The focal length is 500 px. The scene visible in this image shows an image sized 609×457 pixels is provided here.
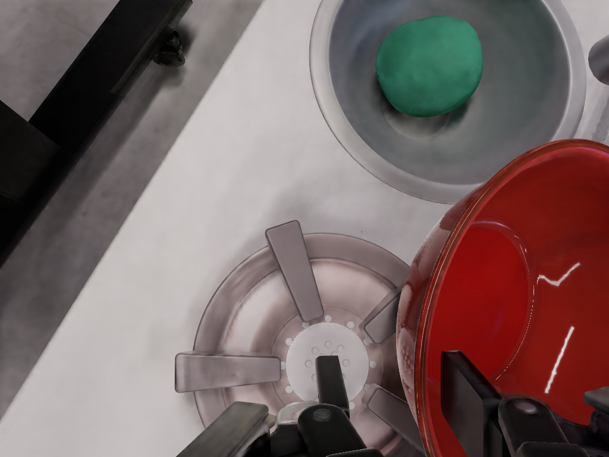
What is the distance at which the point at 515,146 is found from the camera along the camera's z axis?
0.312m

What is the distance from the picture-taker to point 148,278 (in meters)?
0.250

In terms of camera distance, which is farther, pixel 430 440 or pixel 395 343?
pixel 395 343

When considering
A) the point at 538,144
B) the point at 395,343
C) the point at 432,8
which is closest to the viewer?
the point at 395,343

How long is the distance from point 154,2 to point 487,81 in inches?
18.95

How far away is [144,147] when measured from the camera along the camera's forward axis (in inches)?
27.35

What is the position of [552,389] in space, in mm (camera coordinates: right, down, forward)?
(127, 82, 253)

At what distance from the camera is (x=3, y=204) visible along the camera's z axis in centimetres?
58.9

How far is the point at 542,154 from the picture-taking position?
18.2 centimetres

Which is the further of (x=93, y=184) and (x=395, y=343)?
(x=93, y=184)

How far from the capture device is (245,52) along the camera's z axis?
10.75 inches

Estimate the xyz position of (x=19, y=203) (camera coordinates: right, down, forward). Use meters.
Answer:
(-0.340, -0.029, 0.591)

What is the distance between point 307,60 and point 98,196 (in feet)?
1.627

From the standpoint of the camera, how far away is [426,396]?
0.548 feet

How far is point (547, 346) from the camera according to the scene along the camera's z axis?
26.1 centimetres

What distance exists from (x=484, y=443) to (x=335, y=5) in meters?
0.240

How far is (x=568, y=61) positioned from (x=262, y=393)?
25.6cm
